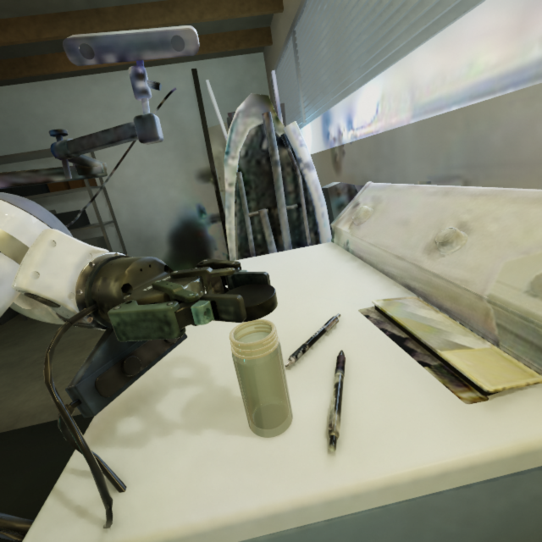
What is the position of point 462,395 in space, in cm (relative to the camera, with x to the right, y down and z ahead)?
(19.2, 12.5, 28.9)

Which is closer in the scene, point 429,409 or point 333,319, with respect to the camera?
point 429,409

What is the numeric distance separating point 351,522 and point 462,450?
10.9cm

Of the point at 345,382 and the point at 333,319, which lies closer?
the point at 345,382

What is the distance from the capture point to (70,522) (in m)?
0.235

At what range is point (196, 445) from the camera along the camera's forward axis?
0.286 meters

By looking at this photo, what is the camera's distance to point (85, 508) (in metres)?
0.245

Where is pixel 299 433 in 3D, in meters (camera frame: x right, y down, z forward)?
(0.028, 0.157, 0.280)

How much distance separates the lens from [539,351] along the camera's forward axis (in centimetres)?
29.9

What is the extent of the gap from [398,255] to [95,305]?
1.608 ft

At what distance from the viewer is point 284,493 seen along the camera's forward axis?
230 millimetres

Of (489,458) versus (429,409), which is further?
(429,409)

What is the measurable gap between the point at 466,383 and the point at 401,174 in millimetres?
1089

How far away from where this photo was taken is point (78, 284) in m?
0.291

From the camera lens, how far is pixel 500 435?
0.245 metres

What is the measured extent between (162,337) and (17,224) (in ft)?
0.661

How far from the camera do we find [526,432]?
244 millimetres
